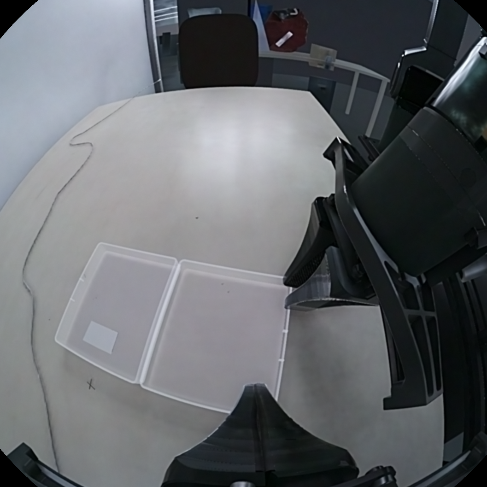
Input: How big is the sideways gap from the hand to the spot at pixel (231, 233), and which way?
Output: Left: 2 centimetres.
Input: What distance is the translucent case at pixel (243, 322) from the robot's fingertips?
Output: 7 centimetres.
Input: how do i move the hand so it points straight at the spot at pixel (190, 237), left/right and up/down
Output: Left: 6 centimetres, then up: 9 centimetres.
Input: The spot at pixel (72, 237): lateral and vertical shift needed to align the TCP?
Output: Left: 21 centimetres, then up: 9 centimetres.
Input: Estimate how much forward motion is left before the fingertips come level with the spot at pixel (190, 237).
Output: 11 centimetres.
